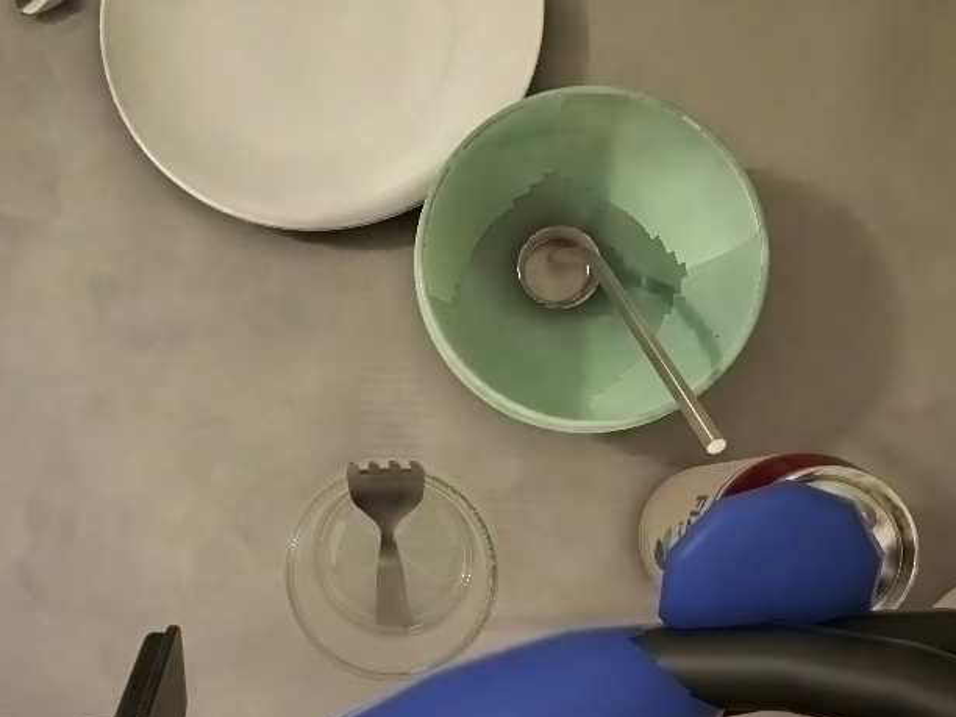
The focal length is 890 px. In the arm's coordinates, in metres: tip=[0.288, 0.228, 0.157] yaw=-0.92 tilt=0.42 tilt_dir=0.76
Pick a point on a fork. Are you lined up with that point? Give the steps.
Fork: at (383, 491)
Spot straight below the gripper: (397, 585)
Gap right in the picture ≈ -0.004 m
Gap up in the picture ≈ 0.034 m
Picture right, in the arm's axes = (cos(yaw), sin(yaw)) = (cos(-0.92), sin(-0.92)) = (0.606, -0.796)
Picture up, in the arm's axes = (-sin(yaw), cos(yaw)) = (0.796, 0.606)
Move = gap right × picture right + gap up × picture up = -0.004 × (0.606, -0.796) + 0.034 × (0.796, 0.606) = (0.025, 0.024) m
Goal = tip + move = (0.288, 0.228) + (0.025, 0.024) = (0.313, 0.252) m
Distance to move = √(0.025² + 0.024²) = 0.035 m
Lined up (within 0.02 m)? 0.035 ≥ 0.02, so no
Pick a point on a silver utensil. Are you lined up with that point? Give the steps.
Silver utensil: at (558, 255)
Spot straight below the gripper: (397, 585)
Gap right in the picture ≈ 0.072 m
Gap up in the picture ≈ 0.142 m
Picture right, in the arm's axes = (cos(yaw), sin(yaw)) = (cos(-0.92), sin(-0.92)) = (0.606, -0.796)
Picture up, in the arm's axes = (-sin(yaw), cos(yaw)) = (0.796, 0.606)
Move = gap right × picture right + gap up × picture up = 0.072 × (0.606, -0.796) + 0.142 × (0.796, 0.606) = (0.157, 0.029) m
Goal = tip + move = (0.288, 0.228) + (0.157, 0.029) = (0.445, 0.257) m
Distance to move = √(0.157² + 0.029²) = 0.160 m
Lined up (within 0.02 m)? 0.160 ≥ 0.02, so no
